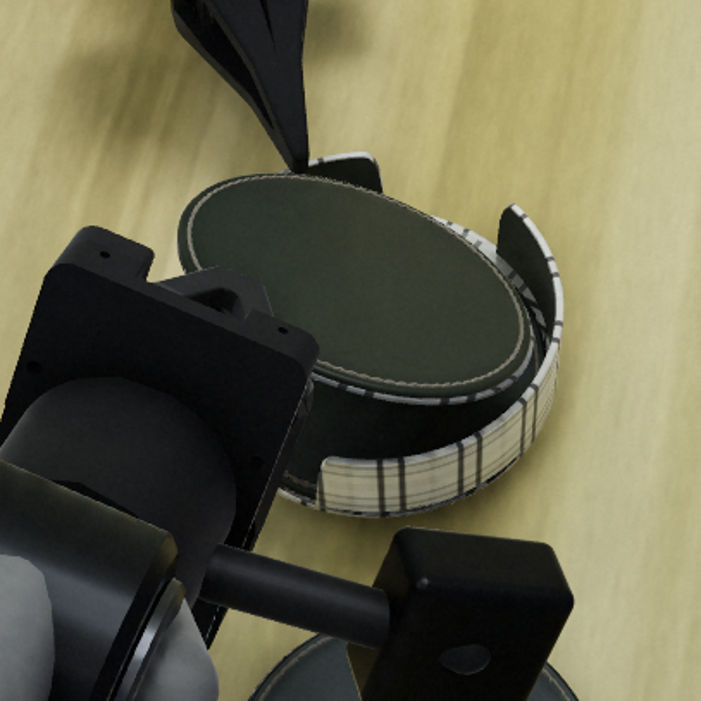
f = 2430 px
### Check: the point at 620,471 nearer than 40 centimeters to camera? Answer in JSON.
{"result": false}

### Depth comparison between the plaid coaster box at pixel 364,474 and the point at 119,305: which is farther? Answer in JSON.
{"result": "plaid coaster box at pixel 364,474"}

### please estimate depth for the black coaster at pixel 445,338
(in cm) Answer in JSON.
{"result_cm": 67.9}

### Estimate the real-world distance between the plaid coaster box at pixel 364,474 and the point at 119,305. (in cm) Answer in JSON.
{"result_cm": 16.0}

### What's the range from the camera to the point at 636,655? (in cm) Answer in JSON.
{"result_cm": 70.3}

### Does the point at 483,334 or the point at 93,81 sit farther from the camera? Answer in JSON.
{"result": "point at 93,81"}

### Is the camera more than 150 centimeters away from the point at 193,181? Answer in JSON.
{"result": false}

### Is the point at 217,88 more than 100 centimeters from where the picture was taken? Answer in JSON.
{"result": false}

